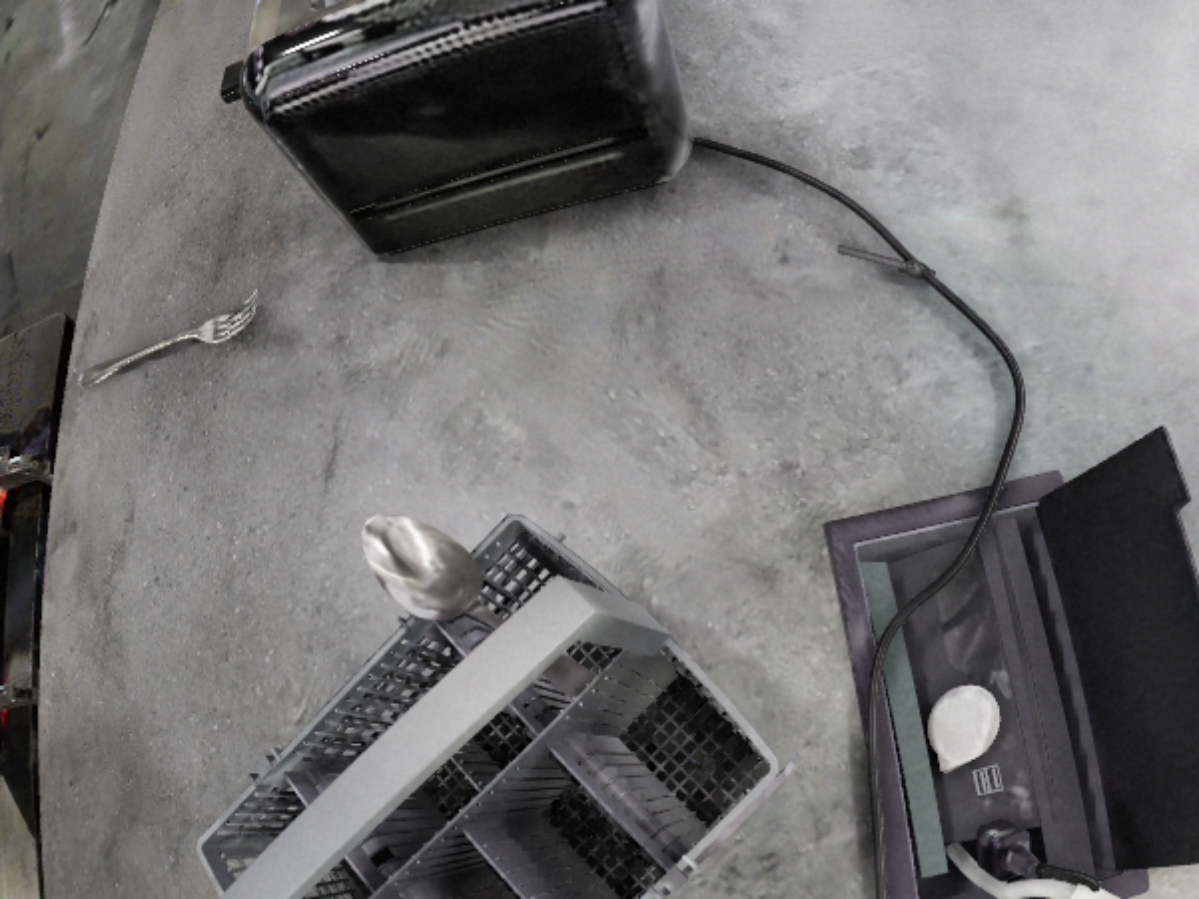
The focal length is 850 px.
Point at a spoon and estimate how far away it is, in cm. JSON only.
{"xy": [419, 577], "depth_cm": 32.2}
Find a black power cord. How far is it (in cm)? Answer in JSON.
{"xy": [922, 272], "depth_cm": 44.6}
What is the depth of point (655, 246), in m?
0.512
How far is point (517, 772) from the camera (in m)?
0.321
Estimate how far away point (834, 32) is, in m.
0.536
